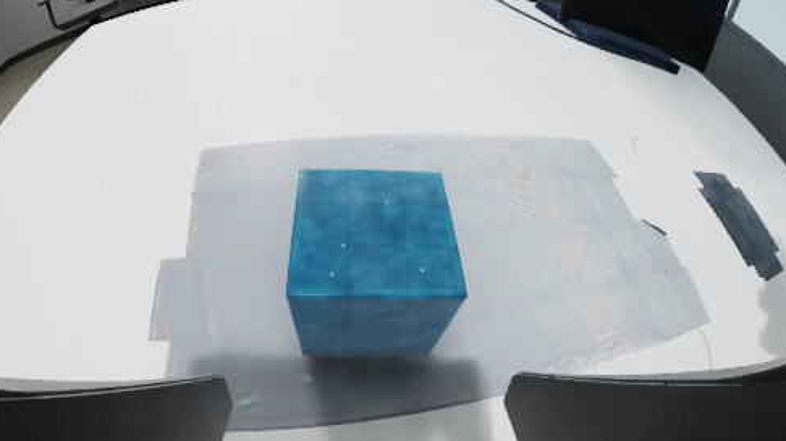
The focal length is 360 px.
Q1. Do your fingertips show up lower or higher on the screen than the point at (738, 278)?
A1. lower

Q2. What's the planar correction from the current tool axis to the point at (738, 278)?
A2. 339 millimeters right; 35 millimeters down

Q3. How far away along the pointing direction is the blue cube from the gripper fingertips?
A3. around 38 millimeters

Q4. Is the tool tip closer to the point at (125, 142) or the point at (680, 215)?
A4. the point at (125, 142)

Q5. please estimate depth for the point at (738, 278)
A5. around 192 millimeters

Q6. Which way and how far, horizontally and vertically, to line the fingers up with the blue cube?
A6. 1 millimeter left and 12 millimeters up

